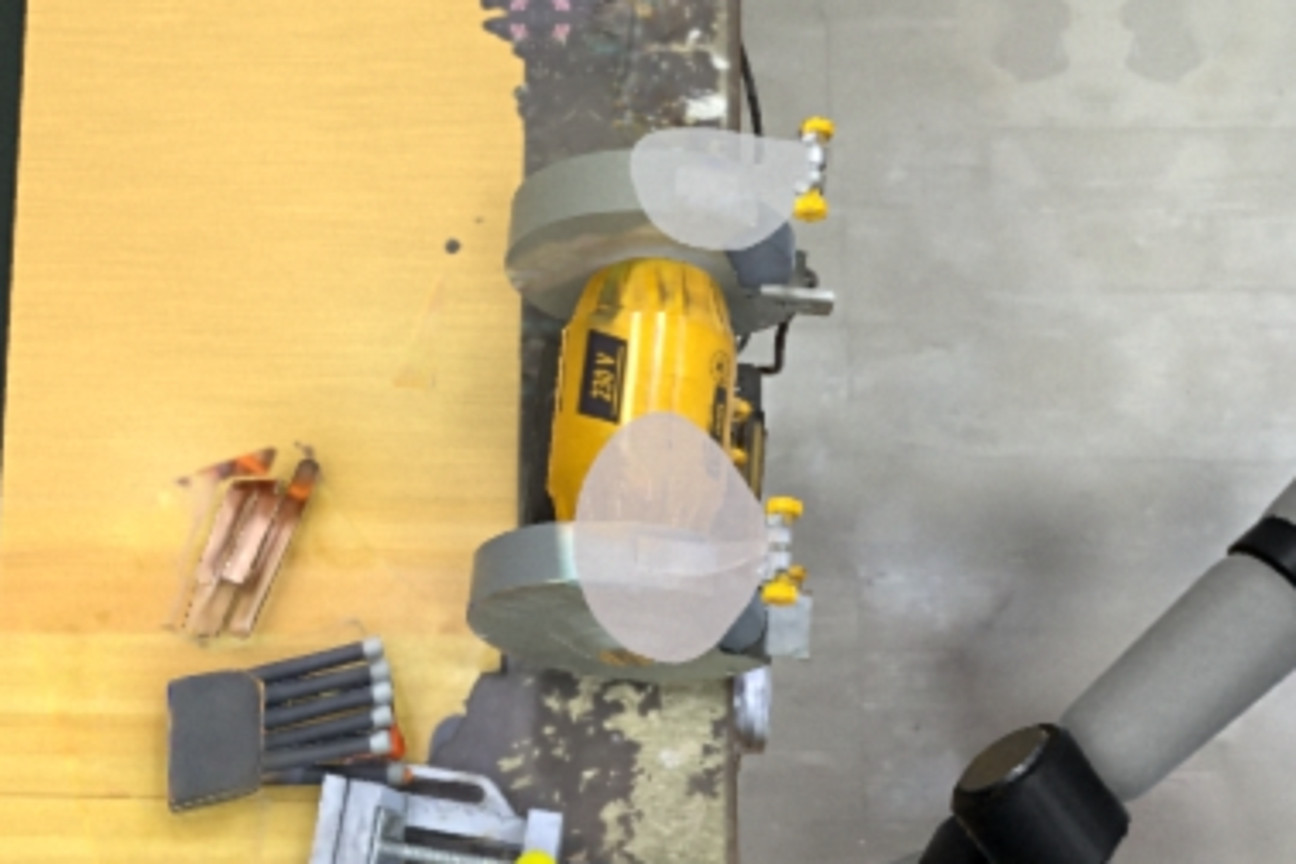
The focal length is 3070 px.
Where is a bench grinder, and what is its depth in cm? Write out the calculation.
Location: (608, 550)
Endpoints: (635, 682), (674, 127)
Apparent size = sqrt((674 - 635)^2 + (682 - 127)^2) = 556 px
Actual size ≈ 30.5 cm
Depth = focal length * actual size / apparent size = 3070 * 30.5 / 556 = 168.4 cm
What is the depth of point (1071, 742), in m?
1.386
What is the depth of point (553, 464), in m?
1.661
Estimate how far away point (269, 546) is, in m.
1.765
